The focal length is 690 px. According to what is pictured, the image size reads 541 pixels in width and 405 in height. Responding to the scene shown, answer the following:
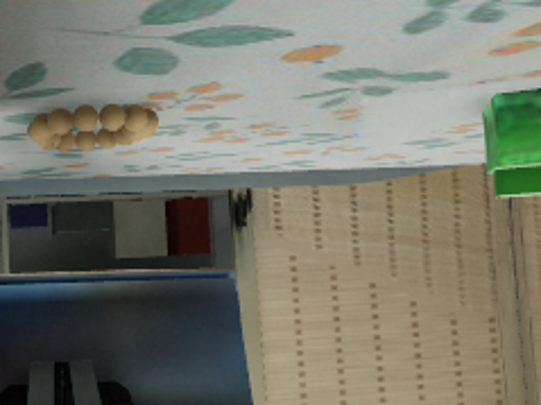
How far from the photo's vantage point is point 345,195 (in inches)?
48.93

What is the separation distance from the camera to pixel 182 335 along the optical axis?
0.156 meters

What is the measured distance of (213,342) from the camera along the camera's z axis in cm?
15.8

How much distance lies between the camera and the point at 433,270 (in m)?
1.298

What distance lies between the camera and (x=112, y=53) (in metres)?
0.279

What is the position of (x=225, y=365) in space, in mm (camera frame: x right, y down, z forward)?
(-11, 36, 157)

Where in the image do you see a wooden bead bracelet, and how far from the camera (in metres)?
[62, 123], 0.362 metres

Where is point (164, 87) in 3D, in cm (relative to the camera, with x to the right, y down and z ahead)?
(-5.4, -5.8, 34.9)

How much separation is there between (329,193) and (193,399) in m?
1.083

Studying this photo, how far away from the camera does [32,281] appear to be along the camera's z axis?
0.150 m

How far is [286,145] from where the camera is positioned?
1.992 ft

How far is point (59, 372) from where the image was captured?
0.138 meters
